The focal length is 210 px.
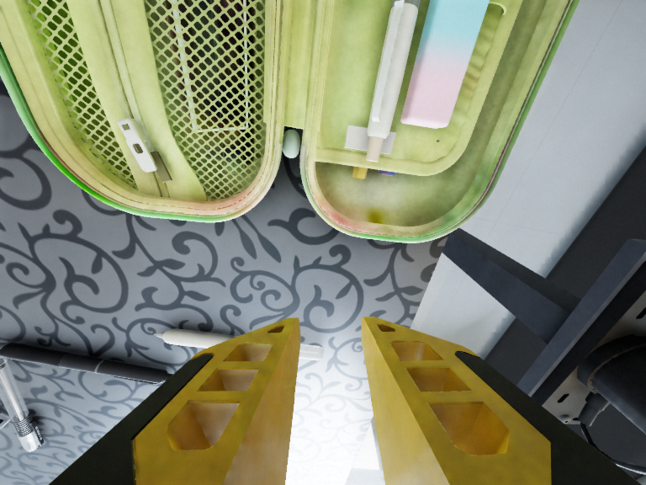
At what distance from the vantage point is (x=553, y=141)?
0.521 metres

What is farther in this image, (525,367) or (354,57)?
(525,367)

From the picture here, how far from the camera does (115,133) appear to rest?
0.300 ft

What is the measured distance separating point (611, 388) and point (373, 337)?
0.824 ft

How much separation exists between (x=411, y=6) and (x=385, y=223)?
9.4 cm

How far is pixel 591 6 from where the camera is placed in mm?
420

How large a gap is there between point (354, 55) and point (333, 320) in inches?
6.75

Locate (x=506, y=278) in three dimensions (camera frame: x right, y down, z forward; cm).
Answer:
(23.8, 4.6, 27.5)

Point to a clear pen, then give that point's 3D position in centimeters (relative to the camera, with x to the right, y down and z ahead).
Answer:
(13, 406), at (-29.7, 15.7, 20.3)

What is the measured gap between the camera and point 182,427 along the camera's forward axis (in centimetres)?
4.2

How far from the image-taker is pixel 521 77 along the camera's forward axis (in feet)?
0.310

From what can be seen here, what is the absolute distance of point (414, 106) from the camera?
93 mm

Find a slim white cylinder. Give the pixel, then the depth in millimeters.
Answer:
(202, 337), 173 millimeters

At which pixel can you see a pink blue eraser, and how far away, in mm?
[444, 28], 82 mm

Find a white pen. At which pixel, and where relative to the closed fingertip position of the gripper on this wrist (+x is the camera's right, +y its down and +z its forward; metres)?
[378, 123], offset (0.022, -0.090, 0.006)

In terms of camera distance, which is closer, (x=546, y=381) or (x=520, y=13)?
(x=520, y=13)

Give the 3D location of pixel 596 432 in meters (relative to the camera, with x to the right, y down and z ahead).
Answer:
(0.627, 0.435, 0.486)

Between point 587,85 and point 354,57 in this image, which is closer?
point 354,57

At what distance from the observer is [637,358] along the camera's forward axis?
16.3cm

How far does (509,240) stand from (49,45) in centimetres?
86.3

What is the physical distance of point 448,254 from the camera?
0.393m
